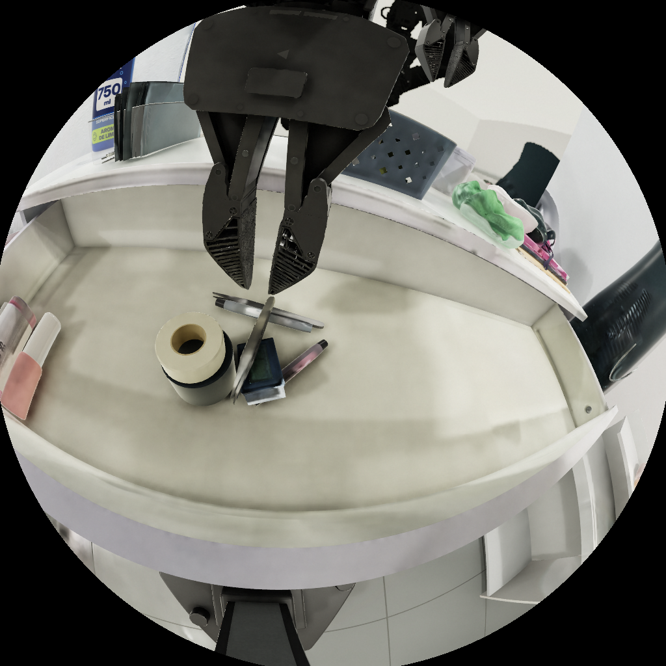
- the green cloth located at (468,201) z distance from camera: 213 mm.
- the silver-grey pen located at (274,318) or the black tape roll located at (207,395) in front: The black tape roll.
- viewer distance to pixel (118,190): 161 mm.
